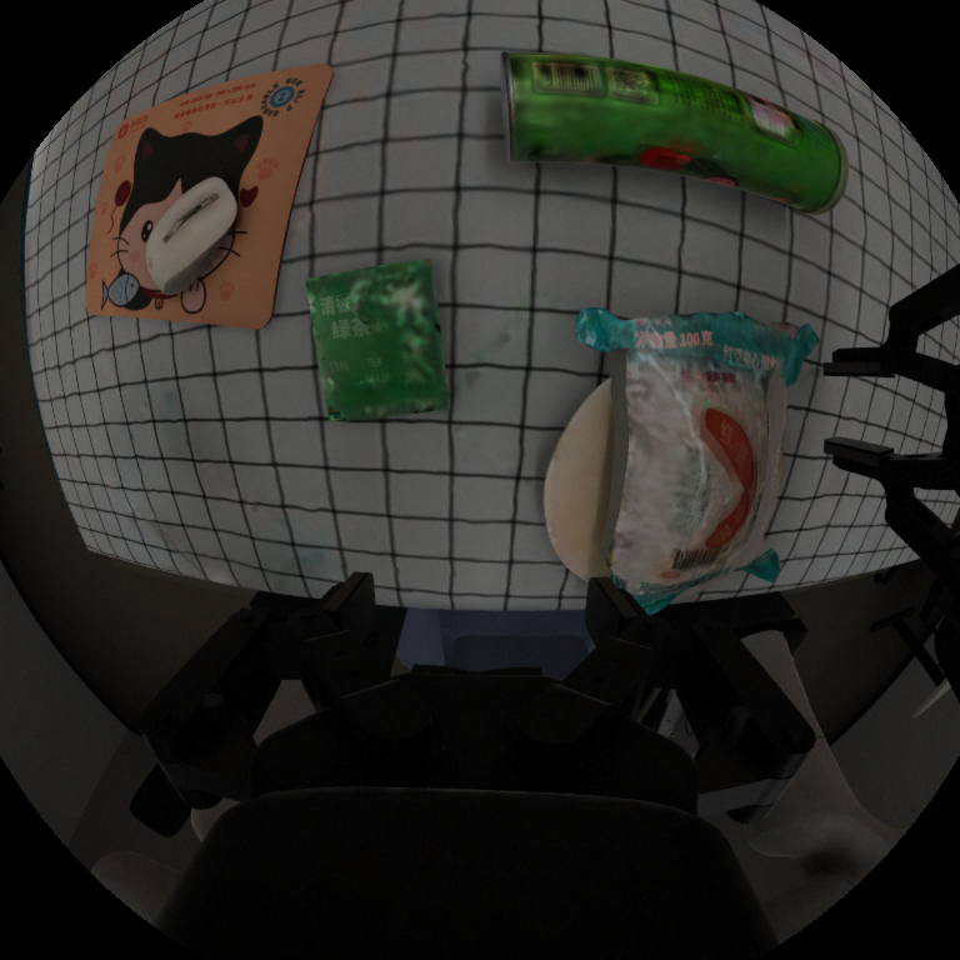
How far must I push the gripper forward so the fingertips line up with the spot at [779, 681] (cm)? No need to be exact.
Approx. 10 centimeters.
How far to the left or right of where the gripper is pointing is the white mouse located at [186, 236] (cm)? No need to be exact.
20 centimeters left, roughly.
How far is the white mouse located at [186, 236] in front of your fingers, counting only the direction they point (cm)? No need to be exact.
About 4 centimeters.
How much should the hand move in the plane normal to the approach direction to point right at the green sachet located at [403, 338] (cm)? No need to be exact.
You'd move 5 centimeters left and 12 centimeters up.
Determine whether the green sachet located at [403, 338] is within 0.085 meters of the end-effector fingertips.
no
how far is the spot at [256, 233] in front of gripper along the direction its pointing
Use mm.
About 67 millimeters along the axis.
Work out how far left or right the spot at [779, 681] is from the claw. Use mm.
304 millimeters right or so.
